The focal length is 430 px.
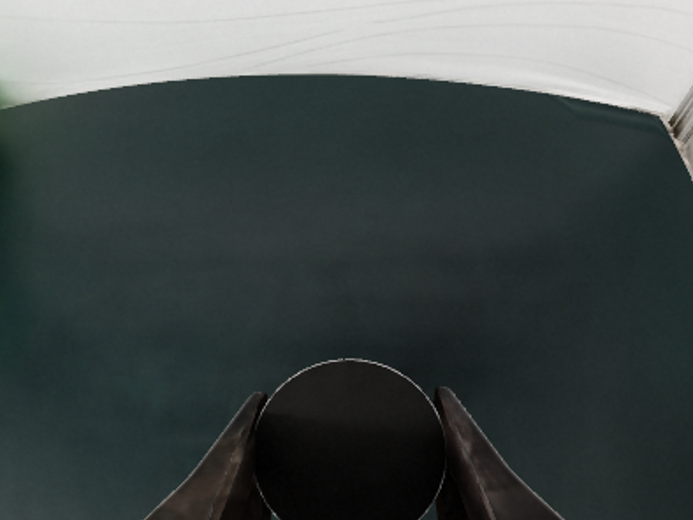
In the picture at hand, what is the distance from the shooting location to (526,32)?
0.342 metres

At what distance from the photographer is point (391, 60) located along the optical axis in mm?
392

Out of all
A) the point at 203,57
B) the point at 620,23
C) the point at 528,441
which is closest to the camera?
the point at 528,441

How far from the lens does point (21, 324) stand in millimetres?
267

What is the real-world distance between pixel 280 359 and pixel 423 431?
184mm

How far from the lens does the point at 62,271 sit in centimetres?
28.8

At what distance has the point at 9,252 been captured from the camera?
29.9 centimetres

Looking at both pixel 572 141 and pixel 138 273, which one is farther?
pixel 572 141

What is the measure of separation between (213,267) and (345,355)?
111 mm

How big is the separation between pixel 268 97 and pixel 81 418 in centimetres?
31.0

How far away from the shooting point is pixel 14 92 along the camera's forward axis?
41.5 cm

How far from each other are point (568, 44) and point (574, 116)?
0.075 metres

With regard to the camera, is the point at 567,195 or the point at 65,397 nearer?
the point at 65,397

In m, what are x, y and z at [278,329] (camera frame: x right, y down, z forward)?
(-0.043, 0.044, 0.265)

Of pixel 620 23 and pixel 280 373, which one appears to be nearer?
pixel 280 373

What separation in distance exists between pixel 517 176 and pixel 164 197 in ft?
0.938

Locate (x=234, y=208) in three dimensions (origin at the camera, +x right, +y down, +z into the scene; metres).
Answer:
(-0.084, -0.039, 0.311)

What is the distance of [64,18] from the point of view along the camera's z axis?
1.088ft

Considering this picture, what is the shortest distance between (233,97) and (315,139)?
0.104 m

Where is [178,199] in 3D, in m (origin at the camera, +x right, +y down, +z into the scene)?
(-0.133, -0.048, 0.317)

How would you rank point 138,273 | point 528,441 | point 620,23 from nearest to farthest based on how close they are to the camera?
1. point 528,441
2. point 138,273
3. point 620,23

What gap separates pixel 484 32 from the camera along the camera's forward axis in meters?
0.350

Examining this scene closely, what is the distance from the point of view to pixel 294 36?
37.2 centimetres
